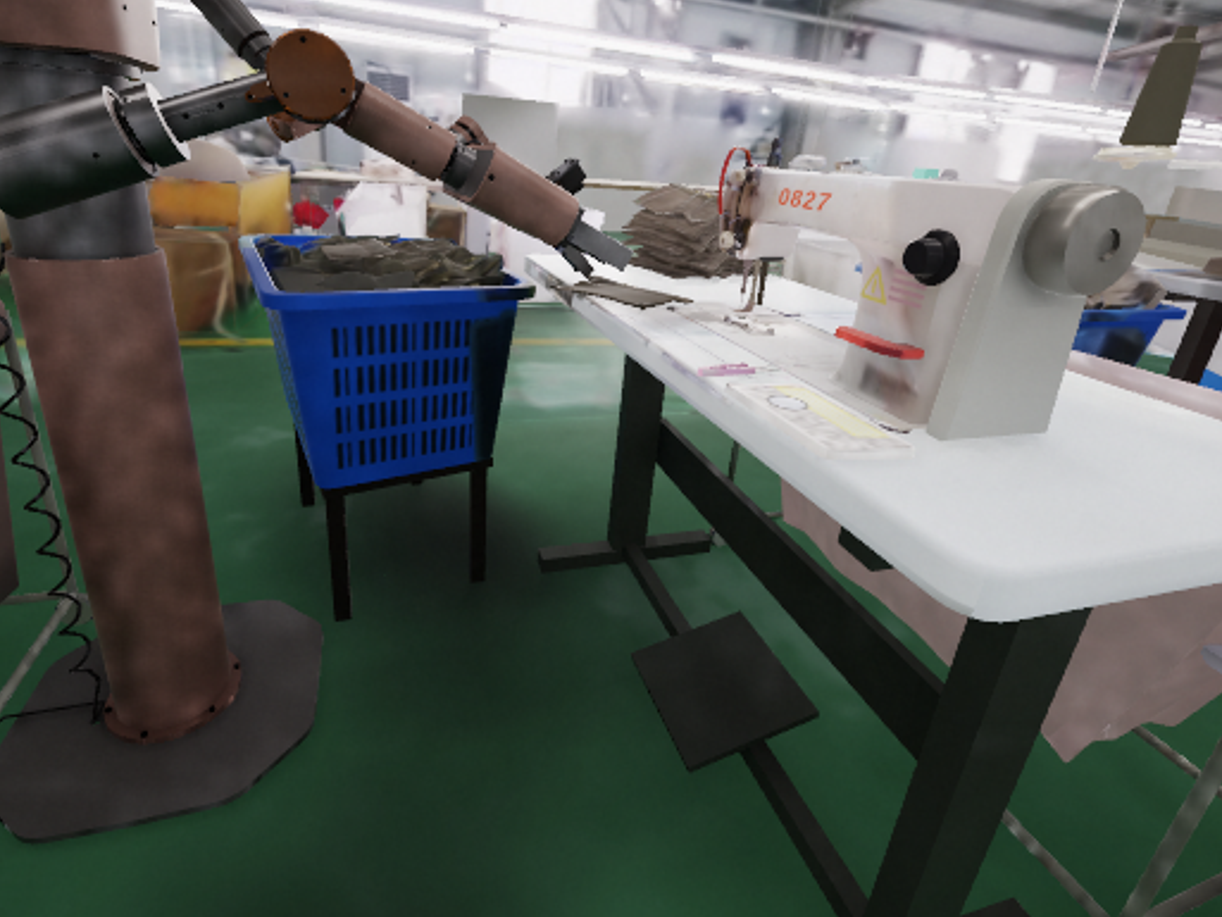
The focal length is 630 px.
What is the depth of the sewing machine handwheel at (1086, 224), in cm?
46.2
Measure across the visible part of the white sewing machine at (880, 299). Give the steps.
Physical size: about 23.8 cm
Endpoints: (865, 414), (898, 176)
Size in the image = sqrt((898 - 865)^2 + (414 - 176)^2) = 240 px
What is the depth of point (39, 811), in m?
0.927
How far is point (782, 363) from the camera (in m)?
0.755
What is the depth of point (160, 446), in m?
0.922
